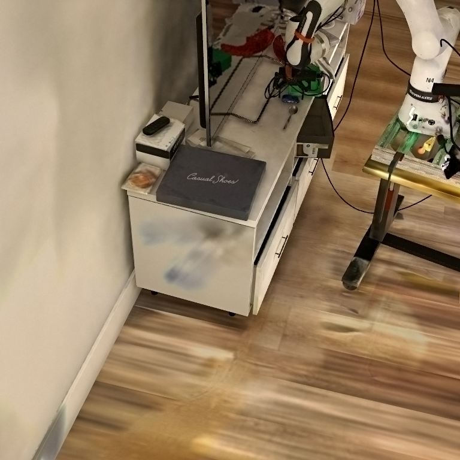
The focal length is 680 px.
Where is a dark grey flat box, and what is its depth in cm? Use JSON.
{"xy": [237, 178], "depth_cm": 230.1}
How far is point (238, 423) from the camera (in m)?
2.369
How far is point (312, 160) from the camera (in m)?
3.031
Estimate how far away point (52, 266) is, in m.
1.903
